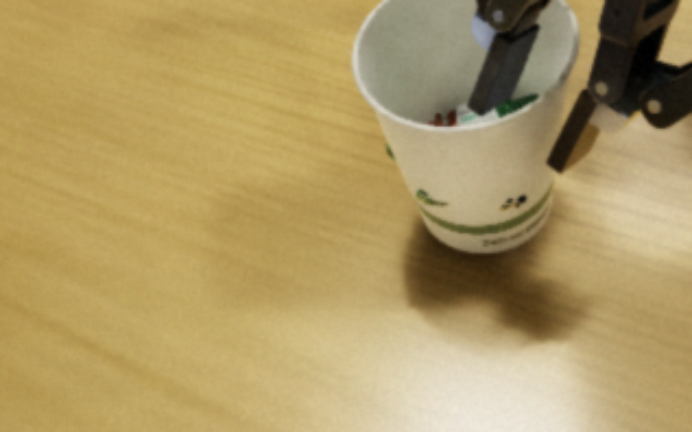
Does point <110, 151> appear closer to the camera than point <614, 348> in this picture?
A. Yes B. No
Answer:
B
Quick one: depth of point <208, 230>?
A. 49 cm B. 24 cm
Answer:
A
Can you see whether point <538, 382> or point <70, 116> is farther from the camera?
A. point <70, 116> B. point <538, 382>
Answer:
A
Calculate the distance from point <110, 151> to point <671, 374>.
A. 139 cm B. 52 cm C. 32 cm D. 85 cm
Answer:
C
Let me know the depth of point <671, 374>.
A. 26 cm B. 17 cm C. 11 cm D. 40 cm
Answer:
D
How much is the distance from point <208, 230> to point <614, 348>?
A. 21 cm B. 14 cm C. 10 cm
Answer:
A
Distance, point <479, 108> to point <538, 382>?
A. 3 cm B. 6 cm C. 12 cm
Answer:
C
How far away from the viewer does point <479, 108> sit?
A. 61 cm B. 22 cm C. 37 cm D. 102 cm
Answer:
C
